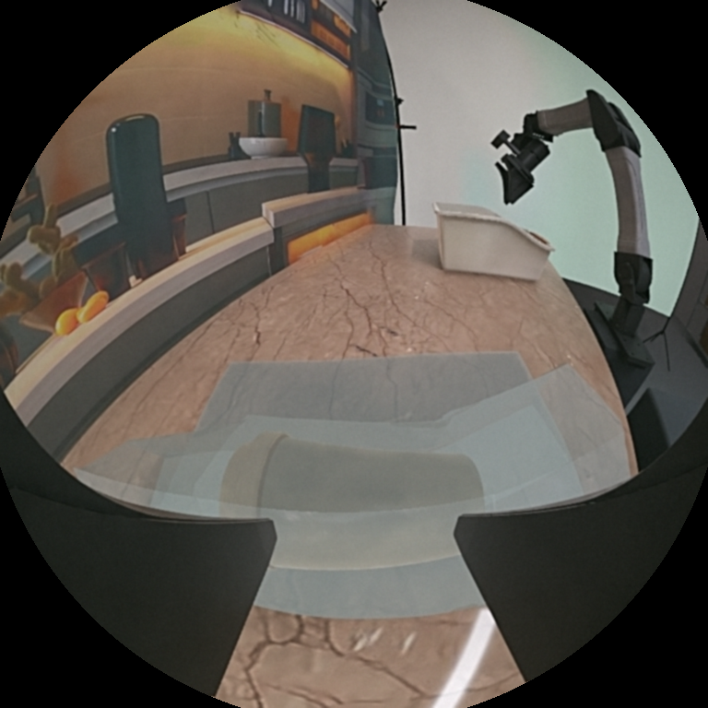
Estimate, in the real 3D scene, the distance from the white crate at (468,231) to pixel (182,377). A rough figure will do.

22 in

Tell me the distance from the camera to the white crate at (468,231). A rough figure will do.

17 in

distance from pixel (108,233) to pixel (533,371)? A rough figure will do.

23 in

How far back from the lens is pixel (182,377)? A rough figure will do.

12 in

am i right that pixel (199,318) is further from camera than pixel (134,332)

yes

Tell me if pixel (533,371) is beyond 25 in from the camera.

no

hey which is further back, pixel (239,185) or pixel (108,233)

pixel (239,185)

